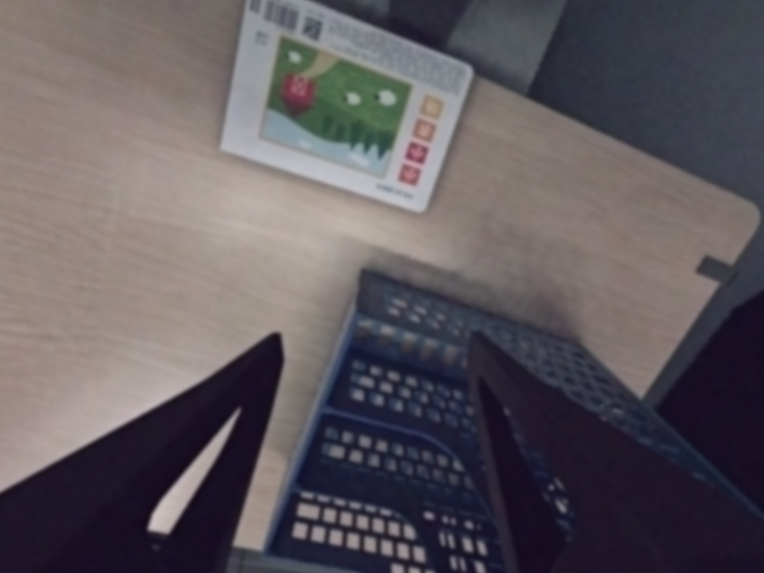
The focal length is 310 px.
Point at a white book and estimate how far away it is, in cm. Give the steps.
Location: (376, 107)
Edge pixels: (234, 62), (450, 139)
Span in the image = sqrt((450 - 234)^2 + (139 - 62)^2) = 229 px
Real span ≈ 17.9 cm
Distance = focal length * real span / span in the image = 310 * 17.9 / 229 = 24.2 cm
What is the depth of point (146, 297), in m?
0.30
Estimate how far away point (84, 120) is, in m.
0.26
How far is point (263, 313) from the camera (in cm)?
31.0
